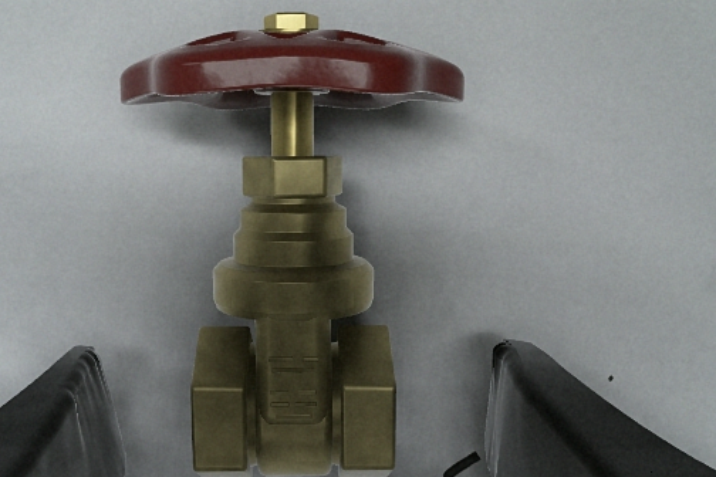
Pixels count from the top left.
Question: Determine the lateral and vertical displacement of the end effector required to align it with the point at [365, 102] in the gripper's frame.
[A] right by 1.1 centimeters, down by 4.2 centimeters
[B] right by 1.1 centimeters, up by 4.2 centimeters
Answer: [B] right by 1.1 centimeters, up by 4.2 centimeters

Question: Should the jaws be shifted right to match up with the point at [135, 87]?
[A] No
[B] Yes
Answer: [A] No

Question: After going 2 centimeters forward, am I still short of the point at [290, 146]?
[A] Yes
[B] No
Answer: [B] No

Question: lateral offset of the point at [290, 146] from the end effector's fingertips.
Answer: Left by 0.3 centimeters.

